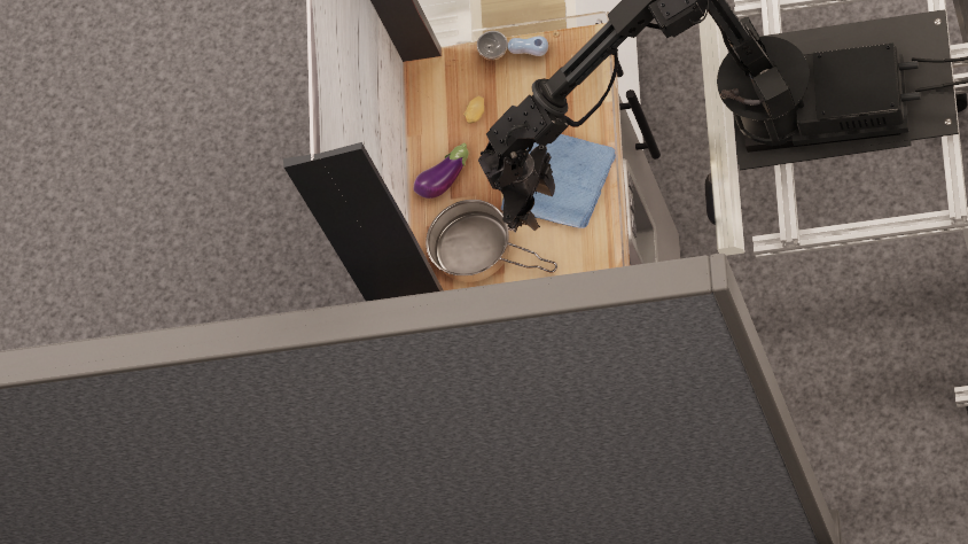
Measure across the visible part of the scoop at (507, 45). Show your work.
Actual span ≈ 8.7 cm
Endpoints: (477, 45), (547, 45)
Span in the image = 547 - 477 = 70 px
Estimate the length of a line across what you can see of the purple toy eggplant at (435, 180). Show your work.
Actual span ≈ 7.4 cm
Endpoints: (417, 194), (467, 156)
Span in the image = sqrt((467 - 417)^2 + (194 - 156)^2) = 63 px
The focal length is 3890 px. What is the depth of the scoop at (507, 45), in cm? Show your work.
Depth = focal length * actual span / span in the image = 3890 * 8.7 / 70 = 483.5 cm
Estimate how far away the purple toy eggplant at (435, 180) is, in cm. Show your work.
Depth = focal length * actual span / span in the image = 3890 * 7.4 / 63 = 456.9 cm
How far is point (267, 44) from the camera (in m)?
5.385
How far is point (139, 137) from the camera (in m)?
5.365
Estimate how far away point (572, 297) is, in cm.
419.1
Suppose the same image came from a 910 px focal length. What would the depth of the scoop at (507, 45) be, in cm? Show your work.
Depth = focal length * actual span / span in the image = 910 * 8.7 / 70 = 113.1 cm
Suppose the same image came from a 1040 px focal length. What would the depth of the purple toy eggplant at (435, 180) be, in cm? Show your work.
Depth = focal length * actual span / span in the image = 1040 * 7.4 / 63 = 122.2 cm
